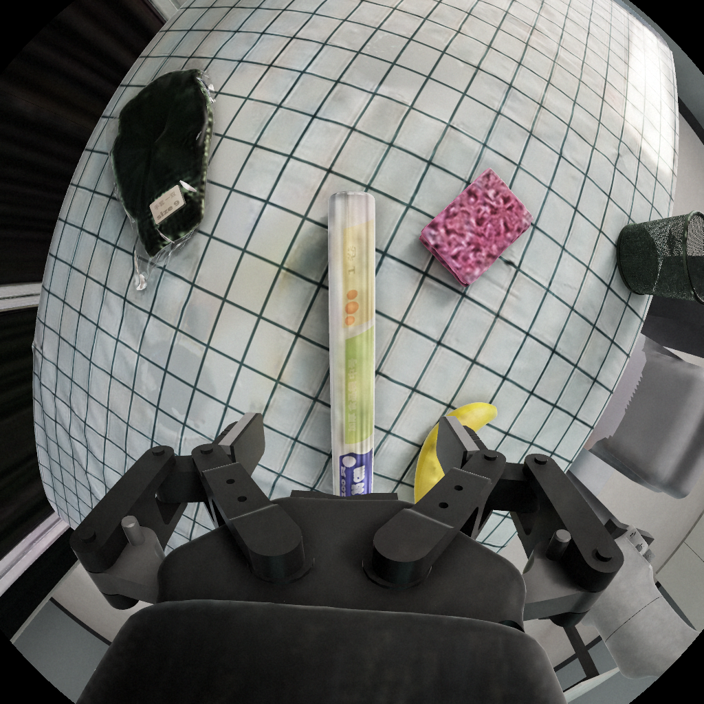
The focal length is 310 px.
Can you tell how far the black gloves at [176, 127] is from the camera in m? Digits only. 0.208
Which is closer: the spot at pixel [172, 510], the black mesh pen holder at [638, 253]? spot at pixel [172, 510]
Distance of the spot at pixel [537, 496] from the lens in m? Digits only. 0.077
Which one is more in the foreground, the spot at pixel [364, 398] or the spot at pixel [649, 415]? spot at pixel [364, 398]
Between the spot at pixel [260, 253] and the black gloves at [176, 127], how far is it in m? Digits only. 0.164
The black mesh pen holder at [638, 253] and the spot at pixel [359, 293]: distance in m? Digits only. 0.287
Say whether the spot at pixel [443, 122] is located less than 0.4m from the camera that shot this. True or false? True
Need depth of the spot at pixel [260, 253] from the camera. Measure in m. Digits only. 0.253
